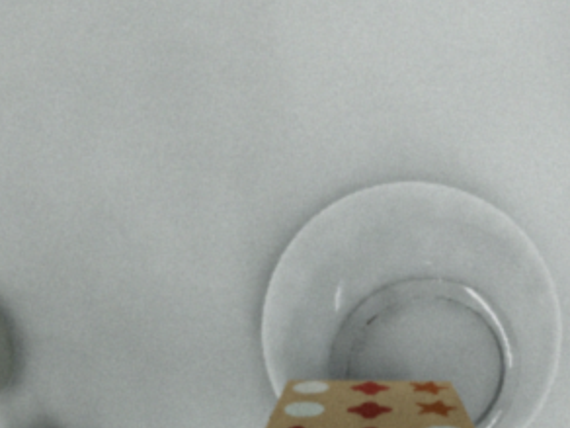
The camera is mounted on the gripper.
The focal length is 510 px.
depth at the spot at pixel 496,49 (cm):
24.9
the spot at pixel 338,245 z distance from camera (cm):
20.3
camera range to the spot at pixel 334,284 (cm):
19.4
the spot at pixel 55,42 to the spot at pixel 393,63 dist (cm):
21.4
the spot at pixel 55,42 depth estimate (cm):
29.5
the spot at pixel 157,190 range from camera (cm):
28.1
